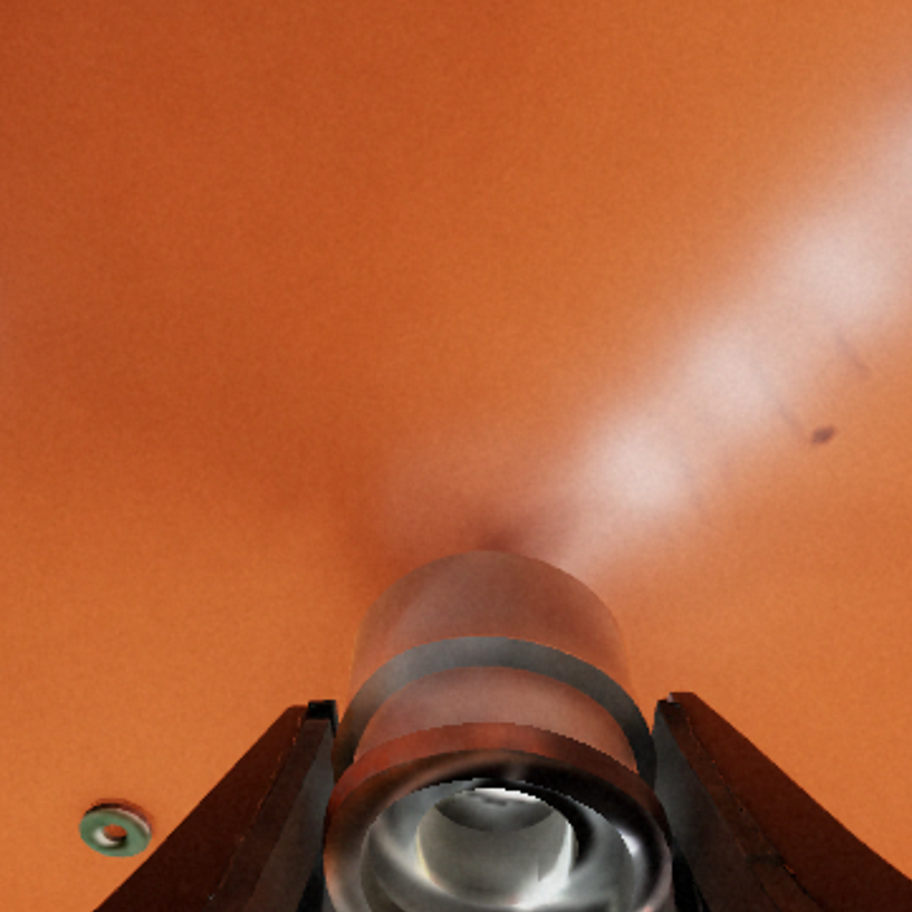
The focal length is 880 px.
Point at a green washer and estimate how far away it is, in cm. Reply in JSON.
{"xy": [102, 840], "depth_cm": 14.0}
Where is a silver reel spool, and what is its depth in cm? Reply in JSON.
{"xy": [478, 693], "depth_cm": 7.9}
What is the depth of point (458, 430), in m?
0.11
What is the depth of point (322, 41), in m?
0.09
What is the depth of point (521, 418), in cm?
10.9
